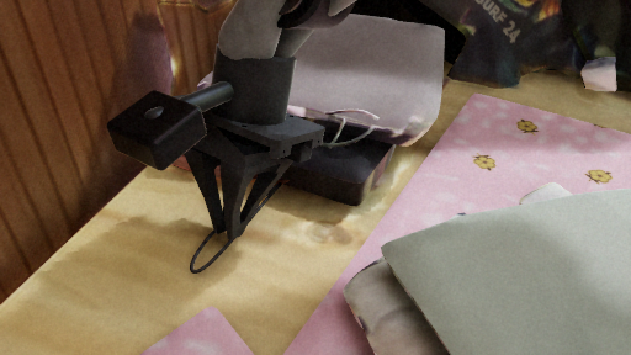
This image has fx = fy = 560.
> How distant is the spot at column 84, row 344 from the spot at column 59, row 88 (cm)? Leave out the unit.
18.9
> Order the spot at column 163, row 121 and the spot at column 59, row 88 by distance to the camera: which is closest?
spot at column 163, row 121
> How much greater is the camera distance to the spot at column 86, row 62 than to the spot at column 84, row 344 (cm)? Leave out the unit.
7.0
